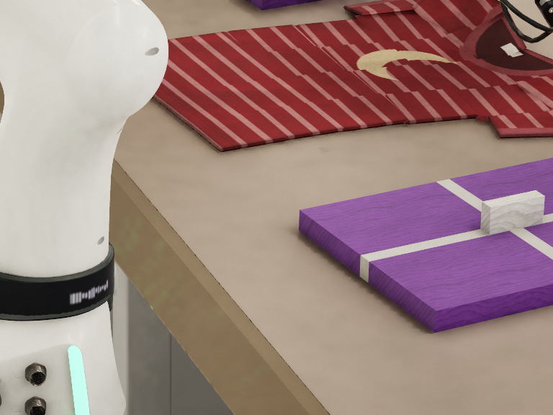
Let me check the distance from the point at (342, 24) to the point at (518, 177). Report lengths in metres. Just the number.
0.46
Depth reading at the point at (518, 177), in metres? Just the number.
2.40
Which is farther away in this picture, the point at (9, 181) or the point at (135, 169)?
point at (135, 169)
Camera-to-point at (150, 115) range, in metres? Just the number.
2.58
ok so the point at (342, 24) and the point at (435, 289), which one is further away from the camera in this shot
point at (342, 24)
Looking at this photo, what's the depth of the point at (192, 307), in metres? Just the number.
2.23
